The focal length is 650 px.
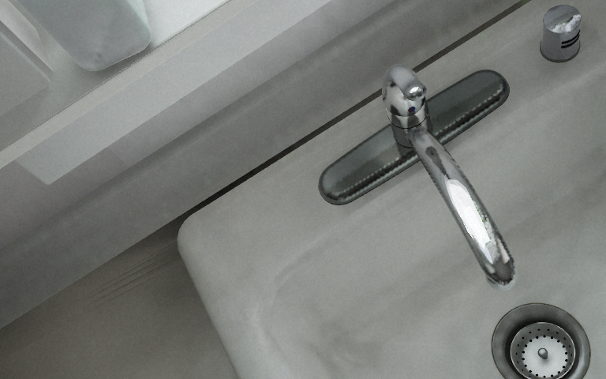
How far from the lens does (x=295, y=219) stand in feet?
2.520

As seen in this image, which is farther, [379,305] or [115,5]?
[379,305]

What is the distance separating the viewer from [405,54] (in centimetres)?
82.7

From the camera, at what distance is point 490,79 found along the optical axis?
763 mm

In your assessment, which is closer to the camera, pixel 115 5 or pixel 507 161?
pixel 115 5

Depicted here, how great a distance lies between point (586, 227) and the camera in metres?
0.867

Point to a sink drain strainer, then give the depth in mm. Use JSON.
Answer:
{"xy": [533, 354], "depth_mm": 851}

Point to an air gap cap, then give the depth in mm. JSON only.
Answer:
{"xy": [564, 24], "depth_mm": 721}

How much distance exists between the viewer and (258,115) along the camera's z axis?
78.4 cm

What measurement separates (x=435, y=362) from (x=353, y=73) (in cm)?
38.5

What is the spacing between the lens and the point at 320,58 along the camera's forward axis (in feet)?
2.519

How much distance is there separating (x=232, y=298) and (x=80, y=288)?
216 mm

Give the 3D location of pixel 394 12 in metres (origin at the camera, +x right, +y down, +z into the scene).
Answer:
(0.107, -0.208, 0.768)

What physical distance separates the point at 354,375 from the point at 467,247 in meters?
0.226

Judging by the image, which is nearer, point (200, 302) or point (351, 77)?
point (200, 302)

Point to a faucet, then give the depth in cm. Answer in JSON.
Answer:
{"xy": [358, 163], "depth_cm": 76.1}

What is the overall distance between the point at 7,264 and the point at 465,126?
56.1cm

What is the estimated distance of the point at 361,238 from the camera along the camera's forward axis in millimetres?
761

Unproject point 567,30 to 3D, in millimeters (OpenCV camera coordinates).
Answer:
(291, -175, 717)

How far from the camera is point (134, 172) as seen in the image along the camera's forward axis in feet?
2.521
